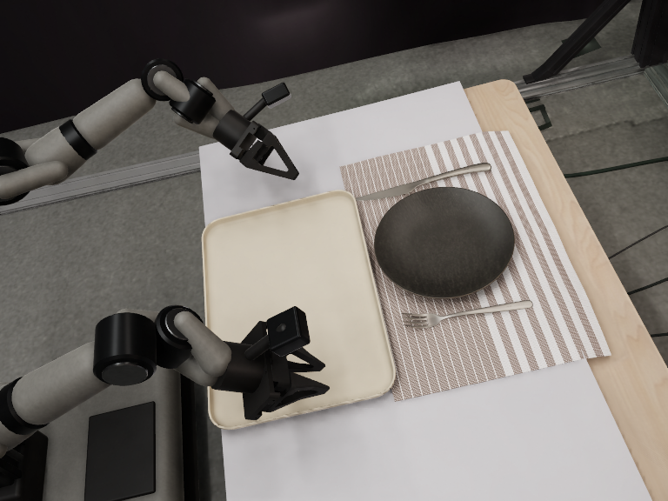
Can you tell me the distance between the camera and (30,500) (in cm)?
131.1

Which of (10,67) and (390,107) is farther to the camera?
(10,67)

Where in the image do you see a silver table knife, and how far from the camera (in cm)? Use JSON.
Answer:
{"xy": [477, 166], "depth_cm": 109.1}

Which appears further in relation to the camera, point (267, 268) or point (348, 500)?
point (267, 268)

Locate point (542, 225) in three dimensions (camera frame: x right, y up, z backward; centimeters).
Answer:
(32.1, 3.8, -101.5)

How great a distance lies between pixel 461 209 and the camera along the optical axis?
3.408 feet

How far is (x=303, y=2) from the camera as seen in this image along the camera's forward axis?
2089 millimetres

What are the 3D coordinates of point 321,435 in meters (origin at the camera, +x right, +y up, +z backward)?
(-0.017, -0.246, -0.877)

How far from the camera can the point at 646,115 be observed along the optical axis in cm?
192.2

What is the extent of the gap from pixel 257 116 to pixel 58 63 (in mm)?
699

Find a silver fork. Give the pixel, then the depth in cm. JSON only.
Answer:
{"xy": [510, 306], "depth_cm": 93.3}

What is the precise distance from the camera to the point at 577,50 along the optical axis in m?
1.94

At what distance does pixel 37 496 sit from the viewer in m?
1.34

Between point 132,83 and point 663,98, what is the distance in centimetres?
158.2

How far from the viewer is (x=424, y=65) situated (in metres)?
2.22

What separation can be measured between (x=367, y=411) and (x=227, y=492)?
8.25 inches

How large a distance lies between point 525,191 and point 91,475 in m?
1.03

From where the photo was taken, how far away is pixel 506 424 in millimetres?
842

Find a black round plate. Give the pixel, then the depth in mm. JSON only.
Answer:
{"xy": [437, 257], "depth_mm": 999}

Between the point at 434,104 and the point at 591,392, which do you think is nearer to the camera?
the point at 591,392
